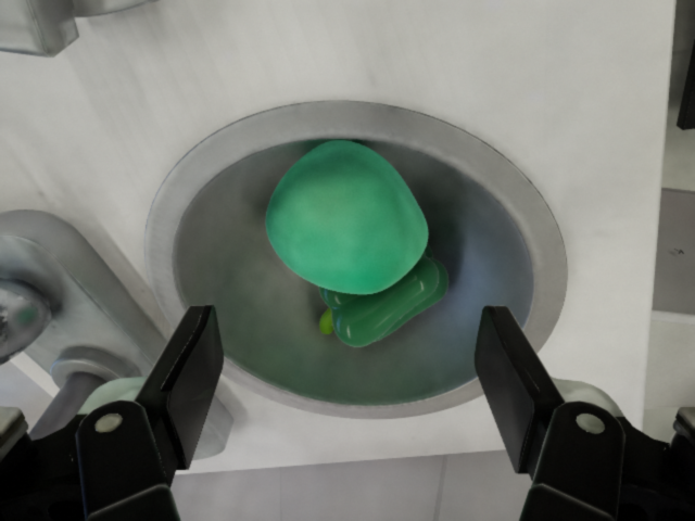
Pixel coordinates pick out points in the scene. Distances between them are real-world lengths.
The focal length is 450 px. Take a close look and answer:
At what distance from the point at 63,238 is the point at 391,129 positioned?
0.423 feet

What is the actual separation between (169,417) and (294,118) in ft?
0.295

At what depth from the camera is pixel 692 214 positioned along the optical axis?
0.399m

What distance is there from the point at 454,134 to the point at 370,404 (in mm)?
144

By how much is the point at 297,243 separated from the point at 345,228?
0.066 feet

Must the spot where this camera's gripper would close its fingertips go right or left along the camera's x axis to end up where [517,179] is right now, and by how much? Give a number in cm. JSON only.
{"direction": "right", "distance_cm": 5.3}

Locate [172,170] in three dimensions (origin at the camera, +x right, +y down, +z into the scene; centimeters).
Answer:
(-5.9, -3.0, 15.3)

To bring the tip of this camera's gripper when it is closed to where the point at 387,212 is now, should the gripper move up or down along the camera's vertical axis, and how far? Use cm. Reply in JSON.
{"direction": "up", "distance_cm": 3.4}

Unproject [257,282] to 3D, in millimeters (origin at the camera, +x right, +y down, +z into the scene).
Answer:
(-47, 12, 237)

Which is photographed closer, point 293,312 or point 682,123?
point 293,312

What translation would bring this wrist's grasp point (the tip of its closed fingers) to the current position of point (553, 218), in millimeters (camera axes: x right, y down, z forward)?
(68, -30, 15)

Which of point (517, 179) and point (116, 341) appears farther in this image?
point (116, 341)

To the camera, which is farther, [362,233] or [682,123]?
[682,123]

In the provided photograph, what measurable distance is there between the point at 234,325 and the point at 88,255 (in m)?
0.073

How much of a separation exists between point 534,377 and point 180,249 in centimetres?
14.0

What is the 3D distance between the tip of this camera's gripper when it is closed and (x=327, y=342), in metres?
0.117

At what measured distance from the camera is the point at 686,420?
0.257ft

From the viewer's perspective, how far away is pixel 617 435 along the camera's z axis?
8.0cm

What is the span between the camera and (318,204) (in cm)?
16.7

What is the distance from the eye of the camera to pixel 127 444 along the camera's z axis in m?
0.077

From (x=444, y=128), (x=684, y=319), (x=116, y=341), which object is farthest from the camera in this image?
(x=684, y=319)

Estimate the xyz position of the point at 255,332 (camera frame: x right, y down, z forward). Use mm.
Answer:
(-47, 37, 232)

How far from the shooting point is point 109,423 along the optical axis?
0.081 meters

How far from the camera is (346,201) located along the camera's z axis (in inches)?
6.54

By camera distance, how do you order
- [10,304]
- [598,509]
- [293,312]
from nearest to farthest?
[598,509] → [10,304] → [293,312]

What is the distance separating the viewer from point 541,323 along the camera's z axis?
180 mm

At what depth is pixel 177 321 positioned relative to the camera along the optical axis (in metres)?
0.201
